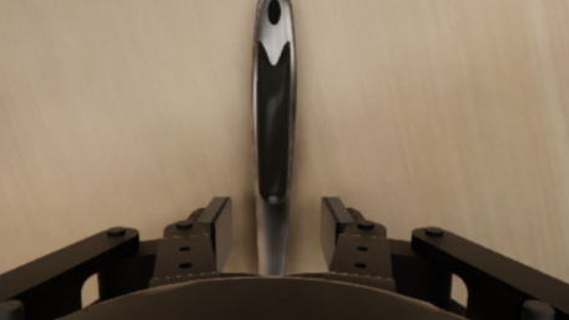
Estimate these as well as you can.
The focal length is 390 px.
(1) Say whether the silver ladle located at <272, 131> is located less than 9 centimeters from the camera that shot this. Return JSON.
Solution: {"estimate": false}
